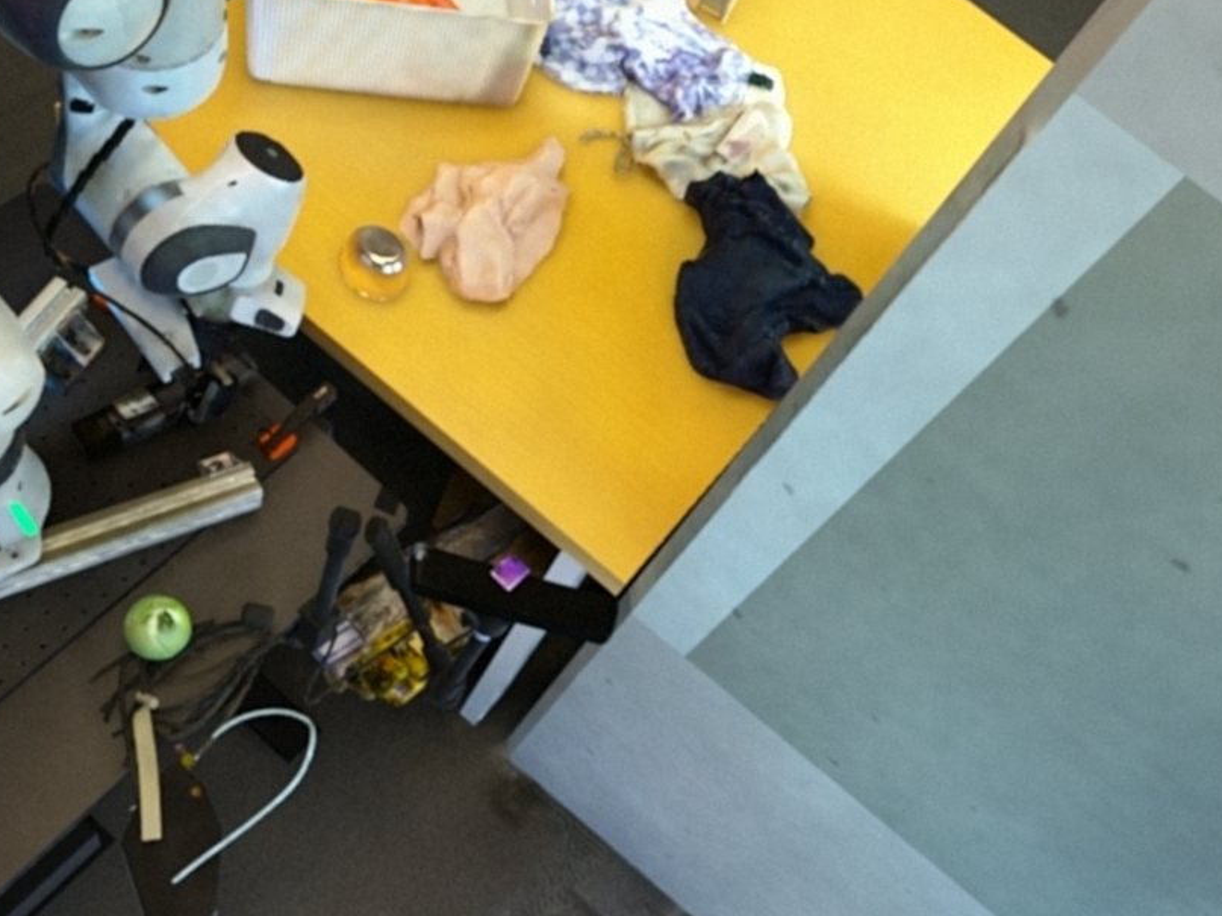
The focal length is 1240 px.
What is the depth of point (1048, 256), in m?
0.813
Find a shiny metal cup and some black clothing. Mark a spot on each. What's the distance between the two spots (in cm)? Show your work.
Shiny metal cup: pixel (371, 258), depth ≈ 146.7 cm
Black clothing: pixel (745, 247), depth ≈ 160.3 cm
Offset across the image ≈ 46.5 cm
Depth offset = 160.3 - 146.7 = 13.6 cm
Straight-line distance = sqrt(offset across the image^2 + depth offset^2) = sqrt(46.5^2 + 13.6^2) = 48.4 cm
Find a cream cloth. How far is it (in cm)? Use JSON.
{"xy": [712, 149], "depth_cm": 172.6}
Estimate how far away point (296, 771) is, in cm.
196.8
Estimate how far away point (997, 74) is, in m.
1.990
